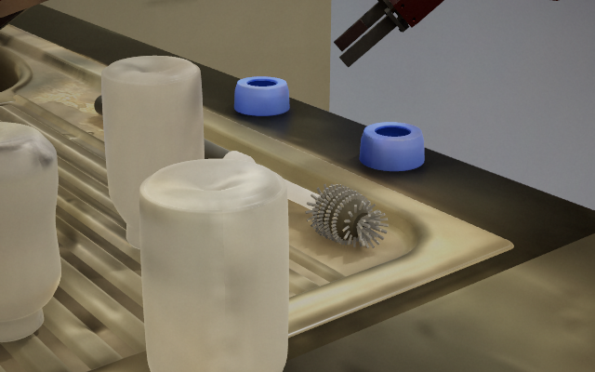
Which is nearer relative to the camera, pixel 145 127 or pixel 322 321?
pixel 322 321

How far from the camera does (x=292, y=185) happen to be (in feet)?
1.88

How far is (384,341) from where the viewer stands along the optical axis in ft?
1.40

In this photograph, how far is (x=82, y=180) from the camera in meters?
0.62

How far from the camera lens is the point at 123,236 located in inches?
21.29

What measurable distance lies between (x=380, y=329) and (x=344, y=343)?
0.070ft

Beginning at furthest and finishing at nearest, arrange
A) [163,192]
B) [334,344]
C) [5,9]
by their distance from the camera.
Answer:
1. [5,9]
2. [334,344]
3. [163,192]

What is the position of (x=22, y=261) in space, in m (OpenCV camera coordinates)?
(-0.119, 0.033, 0.411)

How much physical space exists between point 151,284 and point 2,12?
0.821ft

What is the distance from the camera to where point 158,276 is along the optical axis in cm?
32.5

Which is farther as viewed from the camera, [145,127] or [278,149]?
[278,149]

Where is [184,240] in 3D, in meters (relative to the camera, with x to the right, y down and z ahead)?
(-0.038, 0.018, 0.315)

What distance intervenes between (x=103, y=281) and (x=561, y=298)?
0.23 meters

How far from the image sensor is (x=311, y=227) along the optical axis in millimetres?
562

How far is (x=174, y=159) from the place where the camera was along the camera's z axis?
0.49 metres

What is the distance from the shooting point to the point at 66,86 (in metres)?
0.84

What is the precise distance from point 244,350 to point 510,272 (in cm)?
20.8
